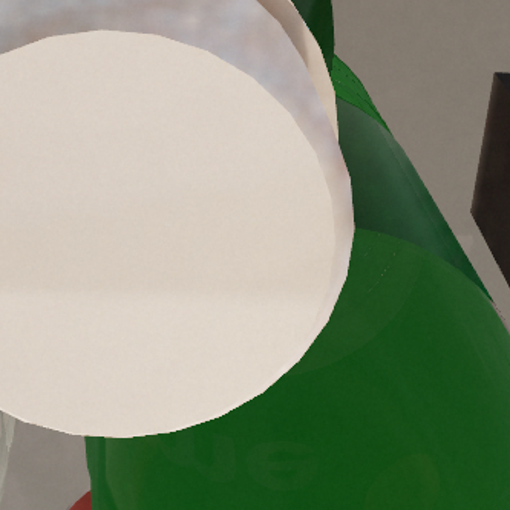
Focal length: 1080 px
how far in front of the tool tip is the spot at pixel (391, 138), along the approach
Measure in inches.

3.2 in.

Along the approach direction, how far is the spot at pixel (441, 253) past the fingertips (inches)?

1.3 in.

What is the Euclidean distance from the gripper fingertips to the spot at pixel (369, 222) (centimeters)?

5.0 cm.

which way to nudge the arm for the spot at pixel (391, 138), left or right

Right.

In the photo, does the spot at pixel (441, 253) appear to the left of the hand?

No.

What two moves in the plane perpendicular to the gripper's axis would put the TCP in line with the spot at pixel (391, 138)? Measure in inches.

Right 1.5 in and down 1.5 in.

